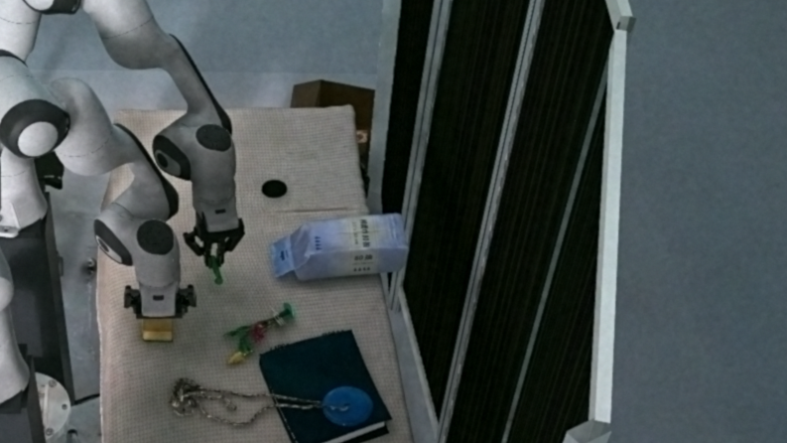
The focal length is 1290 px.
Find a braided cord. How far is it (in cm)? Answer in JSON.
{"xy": [174, 401], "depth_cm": 256.6}
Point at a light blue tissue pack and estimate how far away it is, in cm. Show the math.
Position in the image: (365, 241)
Opposite edges: (272, 253), (406, 241)
Apparent size = sqrt((406 - 272)^2 + (253 - 241)^2) = 135 px
Real size ≈ 29.9 cm
Depth = focal length * real size / apparent size = 1290 * 29.9 / 135 = 285.7 cm
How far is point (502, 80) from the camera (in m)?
2.654
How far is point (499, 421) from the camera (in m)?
2.660
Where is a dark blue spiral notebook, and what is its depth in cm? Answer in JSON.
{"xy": [322, 366], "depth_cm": 266.9}
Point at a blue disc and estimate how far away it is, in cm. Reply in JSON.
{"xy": [351, 393], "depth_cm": 260.5}
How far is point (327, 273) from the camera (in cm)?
283.7
